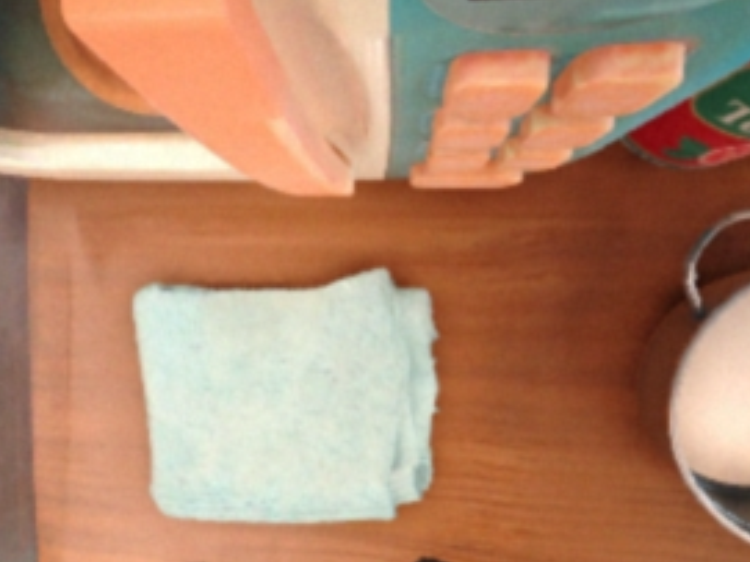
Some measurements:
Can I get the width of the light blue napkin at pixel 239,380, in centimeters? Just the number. 12.1
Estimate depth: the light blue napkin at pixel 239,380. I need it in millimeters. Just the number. 177
